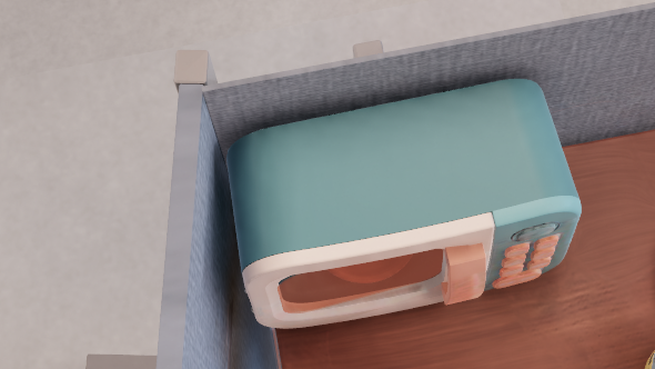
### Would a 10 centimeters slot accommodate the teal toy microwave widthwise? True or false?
False.

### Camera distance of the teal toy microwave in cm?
Roughly 89.2 centimeters.

